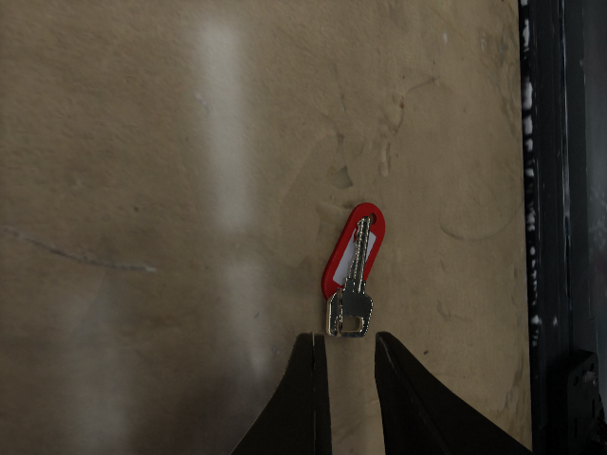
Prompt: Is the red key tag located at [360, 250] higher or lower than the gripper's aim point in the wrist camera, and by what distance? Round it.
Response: up: 3 centimetres

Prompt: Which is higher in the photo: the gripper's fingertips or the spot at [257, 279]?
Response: the spot at [257, 279]

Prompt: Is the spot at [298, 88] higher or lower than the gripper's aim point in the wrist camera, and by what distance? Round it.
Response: up: 9 centimetres

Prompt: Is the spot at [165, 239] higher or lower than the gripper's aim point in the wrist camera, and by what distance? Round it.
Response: up: 4 centimetres

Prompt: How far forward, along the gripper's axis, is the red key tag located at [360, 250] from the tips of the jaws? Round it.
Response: 5 centimetres

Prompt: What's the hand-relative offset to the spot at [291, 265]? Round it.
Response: left: 2 centimetres, up: 3 centimetres, forward: 3 centimetres

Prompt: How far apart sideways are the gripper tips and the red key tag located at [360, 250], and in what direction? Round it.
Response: right: 1 centimetre

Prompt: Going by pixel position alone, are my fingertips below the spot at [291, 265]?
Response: yes

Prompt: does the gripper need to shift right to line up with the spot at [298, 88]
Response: no

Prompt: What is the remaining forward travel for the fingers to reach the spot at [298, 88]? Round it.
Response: 5 centimetres

